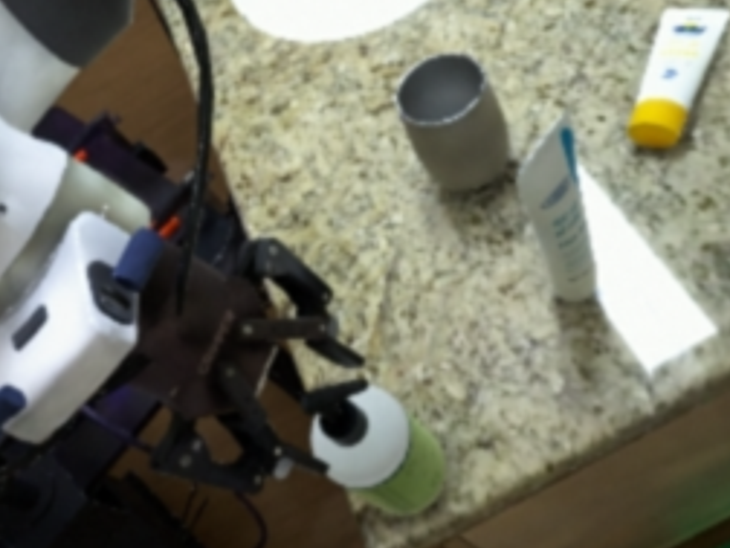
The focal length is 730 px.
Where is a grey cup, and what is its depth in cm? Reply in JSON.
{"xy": [450, 91], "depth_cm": 67.5}
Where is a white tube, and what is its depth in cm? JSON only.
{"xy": [679, 88], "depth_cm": 63.0}
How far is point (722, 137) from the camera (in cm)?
62.1
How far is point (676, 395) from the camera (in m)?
0.534
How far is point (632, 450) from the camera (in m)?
0.698
